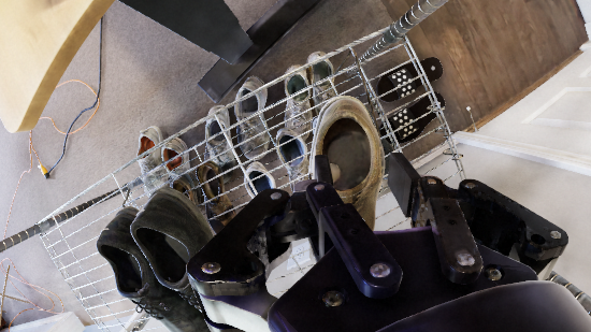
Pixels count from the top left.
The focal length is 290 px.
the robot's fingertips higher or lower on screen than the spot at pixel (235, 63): Lower.
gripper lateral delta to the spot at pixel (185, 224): 21 centimeters left.
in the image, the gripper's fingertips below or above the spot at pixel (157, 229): Above.
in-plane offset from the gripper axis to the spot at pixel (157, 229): 24 centimeters left, 17 centimeters down.
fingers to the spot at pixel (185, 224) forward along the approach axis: 19 centimeters.
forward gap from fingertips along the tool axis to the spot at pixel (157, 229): 15 centimeters.
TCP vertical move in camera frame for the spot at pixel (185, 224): Down.
